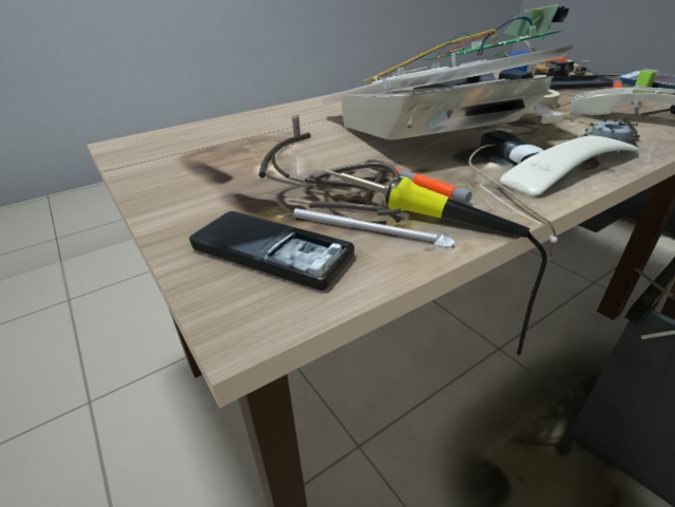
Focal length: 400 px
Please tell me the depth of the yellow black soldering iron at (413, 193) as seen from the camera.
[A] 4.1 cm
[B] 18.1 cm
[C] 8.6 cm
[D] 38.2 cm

D

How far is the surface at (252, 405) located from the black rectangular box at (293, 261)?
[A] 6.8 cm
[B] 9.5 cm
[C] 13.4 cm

C

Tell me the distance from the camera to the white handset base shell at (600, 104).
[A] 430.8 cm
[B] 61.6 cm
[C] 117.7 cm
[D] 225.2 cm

B

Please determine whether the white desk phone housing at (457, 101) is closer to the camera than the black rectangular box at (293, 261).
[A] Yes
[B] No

B

